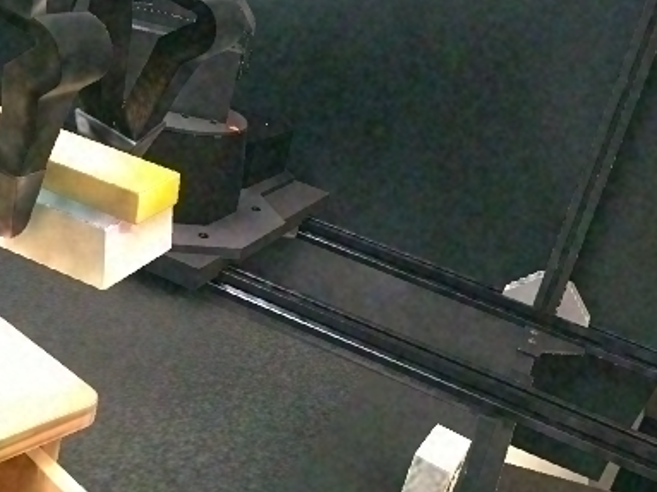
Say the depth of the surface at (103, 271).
23.6cm

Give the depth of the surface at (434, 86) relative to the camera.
73.0cm

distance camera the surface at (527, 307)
70.9cm

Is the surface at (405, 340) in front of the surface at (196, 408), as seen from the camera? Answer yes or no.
No

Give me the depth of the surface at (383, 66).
75.3cm

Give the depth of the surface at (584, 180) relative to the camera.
66.6cm

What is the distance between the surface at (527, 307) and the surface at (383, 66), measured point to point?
25.4cm

